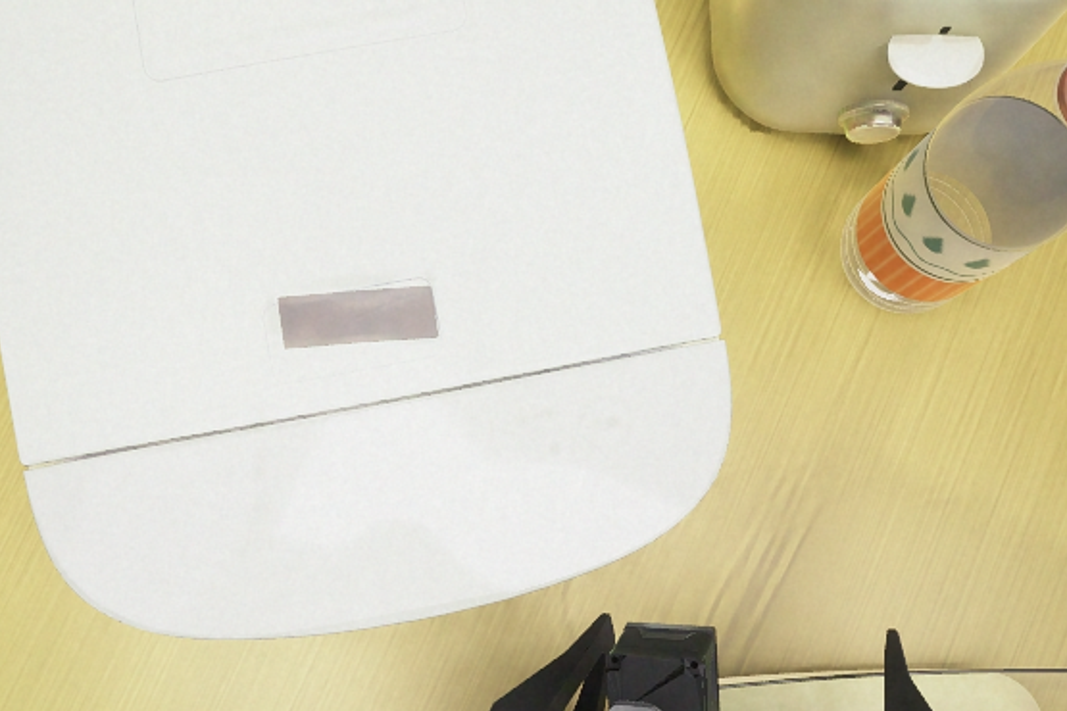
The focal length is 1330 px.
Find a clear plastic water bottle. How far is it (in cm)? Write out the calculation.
Position in the image: (919, 260)
Opposite edges: (944, 117), (1024, 255)
Size in pixels = √((1024 − 944)² + (255 − 117)²) = 160 px
Physical size ≈ 6.1 cm
Distance from the camera = focal length × physical size / size in pixels = 1330 × 6.1 / 160 = 50.7 cm
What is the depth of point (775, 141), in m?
0.648
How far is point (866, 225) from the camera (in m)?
0.590
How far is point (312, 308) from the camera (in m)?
0.431
